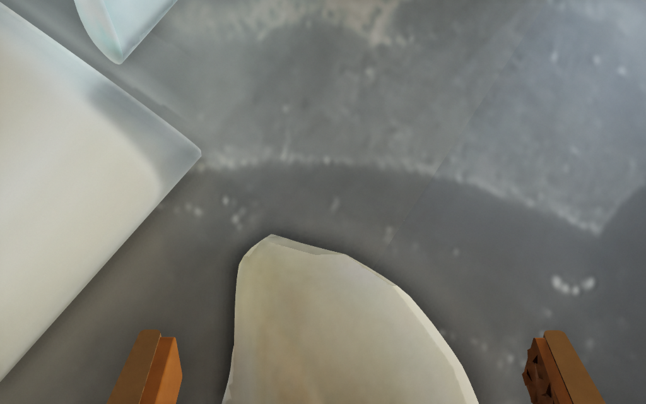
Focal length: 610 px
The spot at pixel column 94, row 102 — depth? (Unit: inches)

5.0

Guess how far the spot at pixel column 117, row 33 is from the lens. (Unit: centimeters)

15.2

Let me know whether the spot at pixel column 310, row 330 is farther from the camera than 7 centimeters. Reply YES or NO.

YES.

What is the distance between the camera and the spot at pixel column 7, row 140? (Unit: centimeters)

11.8

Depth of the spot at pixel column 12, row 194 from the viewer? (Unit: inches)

4.8

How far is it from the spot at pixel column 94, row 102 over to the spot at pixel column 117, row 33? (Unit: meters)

0.034

